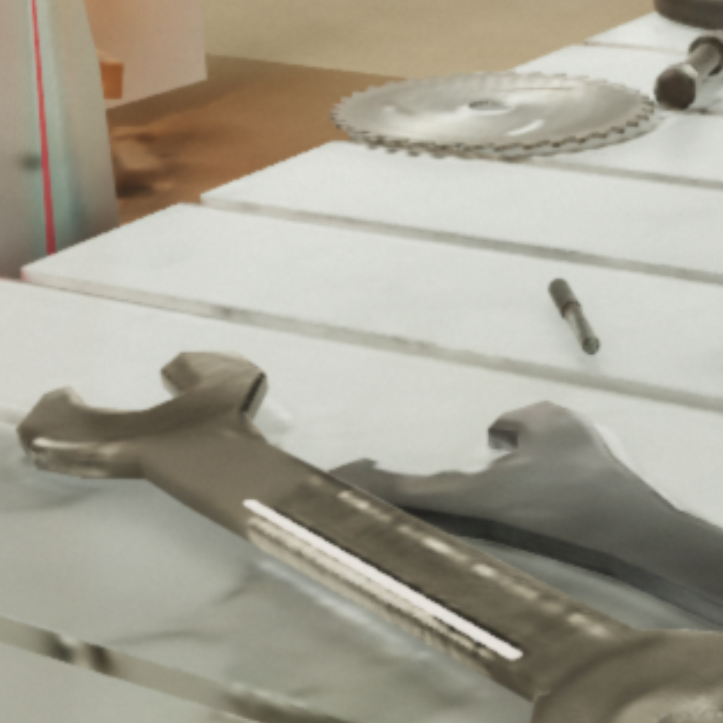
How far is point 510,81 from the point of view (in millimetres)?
855

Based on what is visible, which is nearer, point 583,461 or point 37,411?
point 583,461

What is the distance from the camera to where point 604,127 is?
782 millimetres

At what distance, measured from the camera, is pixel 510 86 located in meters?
0.847

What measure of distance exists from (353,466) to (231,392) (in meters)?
0.042

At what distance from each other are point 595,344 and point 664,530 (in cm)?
11.7

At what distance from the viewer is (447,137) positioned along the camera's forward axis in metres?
0.778

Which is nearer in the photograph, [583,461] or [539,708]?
[539,708]

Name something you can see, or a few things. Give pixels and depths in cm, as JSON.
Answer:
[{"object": "open-end wrench", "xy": [544, 632], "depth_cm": 41.0}, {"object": "silver saw blade", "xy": [530, 120], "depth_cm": 79.5}]

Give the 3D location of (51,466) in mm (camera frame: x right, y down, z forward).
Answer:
(-71, 24, 510)

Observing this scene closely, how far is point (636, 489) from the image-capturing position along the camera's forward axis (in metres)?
0.481

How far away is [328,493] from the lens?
0.471 meters

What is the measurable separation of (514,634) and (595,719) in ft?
0.106

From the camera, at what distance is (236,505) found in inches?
18.57

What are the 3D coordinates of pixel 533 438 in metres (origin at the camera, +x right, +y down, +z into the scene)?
(0.039, 0.017, 0.510)

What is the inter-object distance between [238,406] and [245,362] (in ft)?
0.081

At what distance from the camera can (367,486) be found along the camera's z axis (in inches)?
19.15
